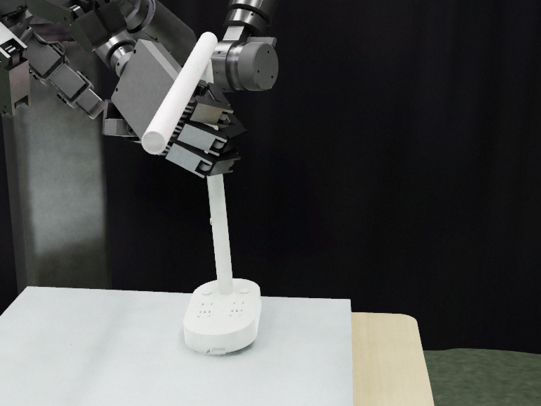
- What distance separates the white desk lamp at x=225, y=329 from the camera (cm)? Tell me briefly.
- That's 110.4 cm.
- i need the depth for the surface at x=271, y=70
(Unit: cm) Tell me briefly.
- I'd say 134.6 cm.
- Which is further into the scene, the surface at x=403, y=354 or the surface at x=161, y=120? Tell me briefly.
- the surface at x=403, y=354
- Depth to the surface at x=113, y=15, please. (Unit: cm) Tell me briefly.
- Somewhere near 76.8 cm.
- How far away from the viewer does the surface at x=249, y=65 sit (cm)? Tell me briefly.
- It's 130.5 cm away.
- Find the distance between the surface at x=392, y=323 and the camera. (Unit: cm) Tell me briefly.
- That's 125.5 cm.
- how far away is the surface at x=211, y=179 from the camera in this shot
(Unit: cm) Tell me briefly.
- The camera is 114.9 cm from the surface at x=211, y=179.
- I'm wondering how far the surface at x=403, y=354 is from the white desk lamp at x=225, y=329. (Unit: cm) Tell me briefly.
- Best guess: 24.9 cm.
